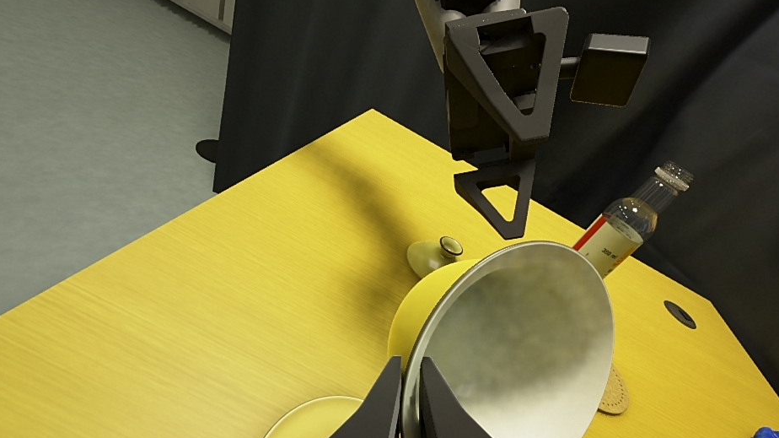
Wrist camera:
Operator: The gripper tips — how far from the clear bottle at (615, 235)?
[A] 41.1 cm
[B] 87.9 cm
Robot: [A] 41.1 cm
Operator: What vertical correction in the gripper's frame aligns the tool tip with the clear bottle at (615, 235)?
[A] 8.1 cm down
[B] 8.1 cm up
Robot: [A] 8.1 cm down
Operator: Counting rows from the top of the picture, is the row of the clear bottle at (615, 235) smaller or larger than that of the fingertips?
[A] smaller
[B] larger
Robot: [A] smaller
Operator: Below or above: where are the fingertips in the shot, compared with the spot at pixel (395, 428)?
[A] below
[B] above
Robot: [B] above
